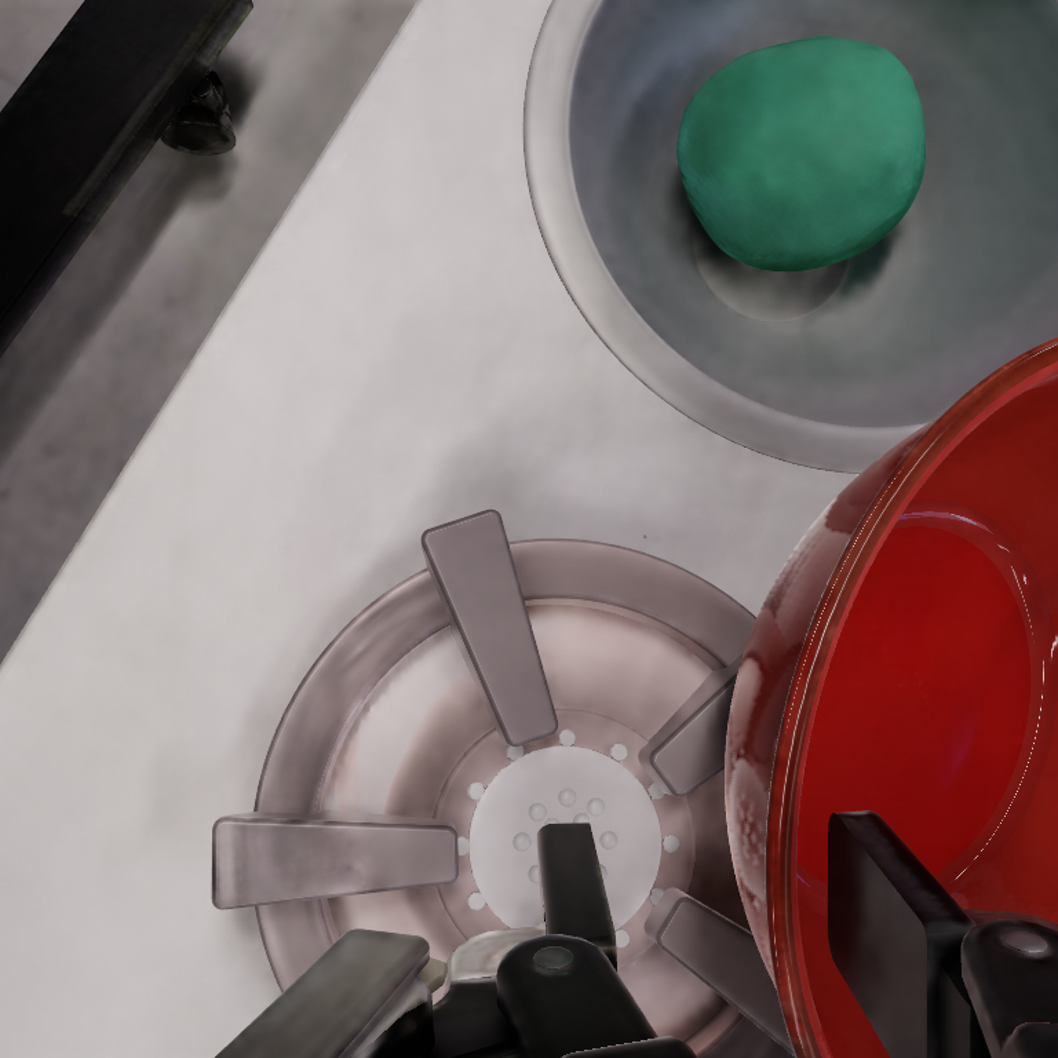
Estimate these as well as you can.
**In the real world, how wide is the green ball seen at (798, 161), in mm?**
~63 mm

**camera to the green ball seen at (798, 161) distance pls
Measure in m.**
~0.290 m

